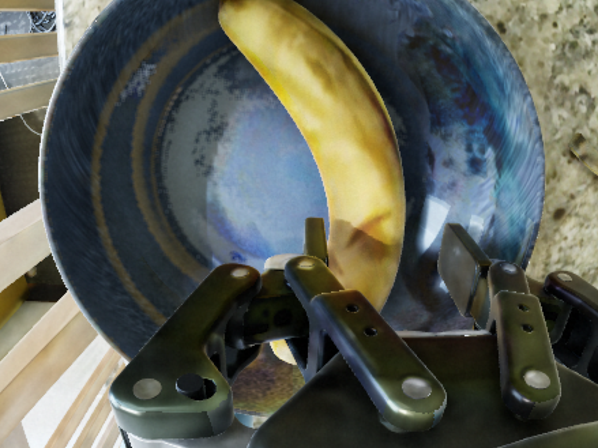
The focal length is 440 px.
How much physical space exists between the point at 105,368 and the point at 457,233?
16.86 inches

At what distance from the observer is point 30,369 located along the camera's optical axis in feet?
0.919

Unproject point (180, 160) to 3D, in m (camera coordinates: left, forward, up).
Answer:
(0.055, 0.195, 0.029)

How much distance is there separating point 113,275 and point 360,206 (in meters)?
0.110

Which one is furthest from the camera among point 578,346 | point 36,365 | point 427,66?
point 36,365

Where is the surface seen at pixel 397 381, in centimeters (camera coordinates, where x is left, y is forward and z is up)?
(-1.7, 7.3, -2.8)

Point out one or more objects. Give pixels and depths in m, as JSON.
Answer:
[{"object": "ripe banana", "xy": [331, 134], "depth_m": 0.156}]

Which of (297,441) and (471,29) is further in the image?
(471,29)

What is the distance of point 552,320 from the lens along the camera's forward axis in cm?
11.7

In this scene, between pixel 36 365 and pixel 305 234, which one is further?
pixel 36 365

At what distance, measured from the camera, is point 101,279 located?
0.565 ft

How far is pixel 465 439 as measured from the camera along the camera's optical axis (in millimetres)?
67

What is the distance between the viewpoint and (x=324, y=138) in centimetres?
15.8

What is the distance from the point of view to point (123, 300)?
0.180 metres

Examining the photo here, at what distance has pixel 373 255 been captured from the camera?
0.567ft

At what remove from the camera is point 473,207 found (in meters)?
0.180

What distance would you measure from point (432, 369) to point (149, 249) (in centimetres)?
14.8

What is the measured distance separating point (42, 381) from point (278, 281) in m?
0.282
